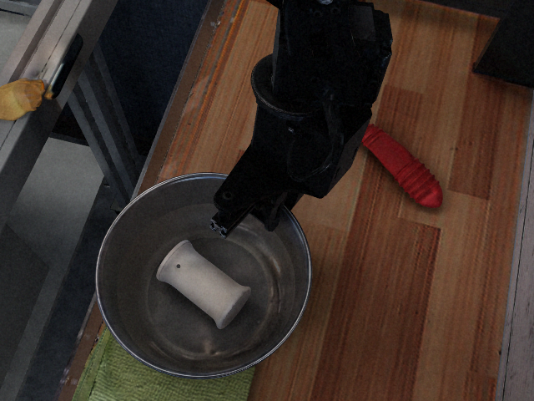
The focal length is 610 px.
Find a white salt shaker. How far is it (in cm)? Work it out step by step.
Pixel: (208, 292)
Endpoints: (167, 254), (238, 311)
Apparent span = √((238 − 167)² + (311 − 254)²) = 91 px
Real span ≈ 5.5 cm
Distance from the camera = focal length × real span / apparent span = 610 × 5.5 / 91 = 36.9 cm
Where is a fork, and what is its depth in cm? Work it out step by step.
Pixel: (385, 147)
Endpoints: (393, 176), (413, 156)
Apparent span = √((413 − 393)² + (176 − 156)²) = 28 px
Real span ≈ 2.0 cm
Distance from the camera = focal length × real span / apparent span = 610 × 2.0 / 28 = 43.6 cm
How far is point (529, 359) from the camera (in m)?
0.342
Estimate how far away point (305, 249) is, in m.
0.348
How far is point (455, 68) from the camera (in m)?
0.479
